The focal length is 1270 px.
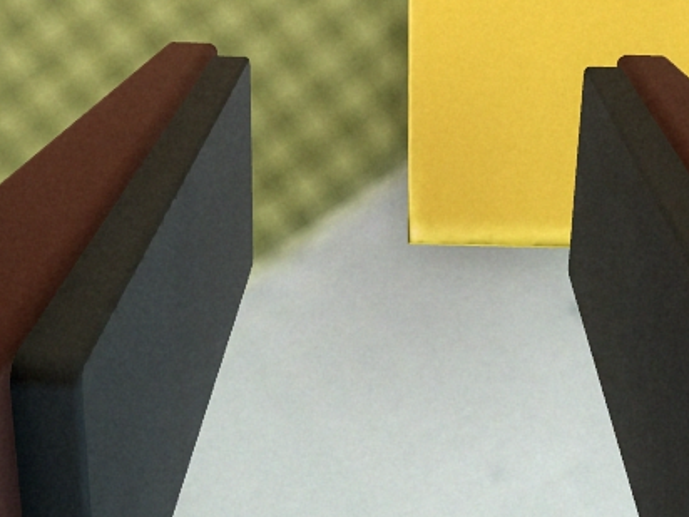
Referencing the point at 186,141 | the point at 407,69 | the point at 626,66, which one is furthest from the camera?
the point at 407,69

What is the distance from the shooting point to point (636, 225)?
0.08 m

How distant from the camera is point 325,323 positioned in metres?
0.17

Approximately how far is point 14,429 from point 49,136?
114 mm

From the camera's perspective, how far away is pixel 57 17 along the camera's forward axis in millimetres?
161

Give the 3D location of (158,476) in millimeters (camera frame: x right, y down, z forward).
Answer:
(-11, 12, 73)

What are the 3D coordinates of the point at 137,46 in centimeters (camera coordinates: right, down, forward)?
(-2.6, -2.7, 16.1)

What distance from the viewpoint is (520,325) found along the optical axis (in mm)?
169

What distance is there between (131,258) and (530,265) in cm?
10.7

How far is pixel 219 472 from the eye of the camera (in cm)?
17.7

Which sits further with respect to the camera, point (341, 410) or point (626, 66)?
point (341, 410)

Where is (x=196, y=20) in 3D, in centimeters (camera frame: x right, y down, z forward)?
(-1.9, -3.0, 16.0)

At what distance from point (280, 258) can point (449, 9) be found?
0.04 m

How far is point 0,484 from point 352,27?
0.11 metres

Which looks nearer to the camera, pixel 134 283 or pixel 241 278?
pixel 134 283

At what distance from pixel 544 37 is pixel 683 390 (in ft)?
0.31

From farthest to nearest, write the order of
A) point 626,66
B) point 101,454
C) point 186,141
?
point 626,66, point 186,141, point 101,454

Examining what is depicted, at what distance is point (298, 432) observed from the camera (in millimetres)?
175

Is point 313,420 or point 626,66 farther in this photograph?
point 313,420

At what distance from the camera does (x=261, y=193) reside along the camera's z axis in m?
0.17

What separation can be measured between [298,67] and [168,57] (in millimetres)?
59

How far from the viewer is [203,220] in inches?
3.39

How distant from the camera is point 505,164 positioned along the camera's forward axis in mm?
160
